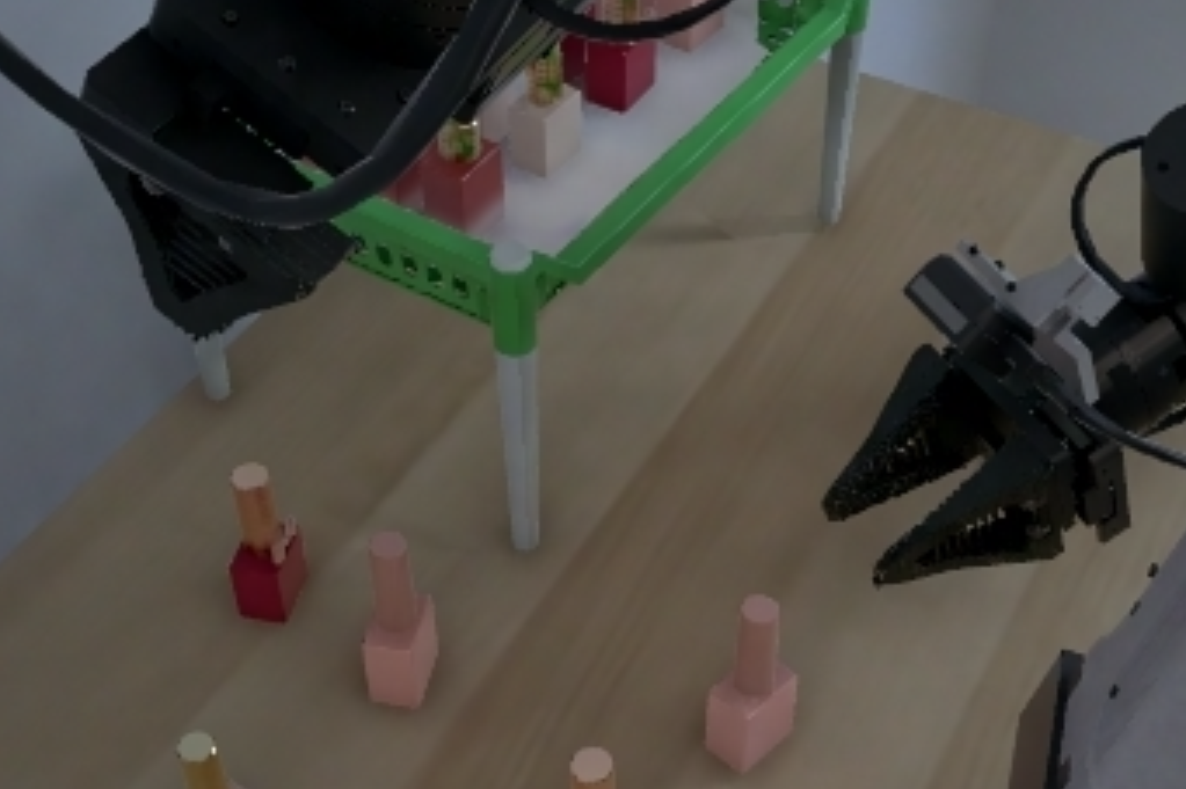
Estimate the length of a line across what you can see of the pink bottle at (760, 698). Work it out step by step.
Actual size ≈ 4.9 cm
Edges: (710, 750), (789, 670)
Apparent size = √((789 − 710)² + (750 − 670)²) = 112 px
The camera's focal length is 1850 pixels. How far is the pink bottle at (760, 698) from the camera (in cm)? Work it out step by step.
Distance = focal length × actual size ÷ apparent size = 1850 × 4.9 ÷ 112 = 80.9 cm
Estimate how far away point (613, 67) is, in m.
0.851
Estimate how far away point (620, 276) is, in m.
0.977
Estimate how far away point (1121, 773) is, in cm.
53.7
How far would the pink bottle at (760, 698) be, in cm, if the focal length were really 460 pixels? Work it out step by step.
Distance = focal length × actual size ÷ apparent size = 460 × 4.9 ÷ 112 = 20.1 cm
